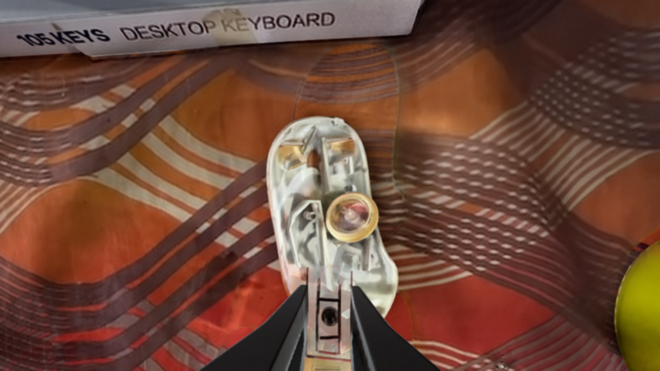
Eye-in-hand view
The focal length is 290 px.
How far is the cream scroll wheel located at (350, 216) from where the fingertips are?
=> The cream scroll wheel located at (350, 216) is located 0.040 meters from the end effector's fingertips.
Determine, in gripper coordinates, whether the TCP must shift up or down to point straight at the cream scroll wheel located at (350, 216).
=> In the gripper's frame, pointing straight at the cream scroll wheel located at (350, 216) requires the gripper to move up.
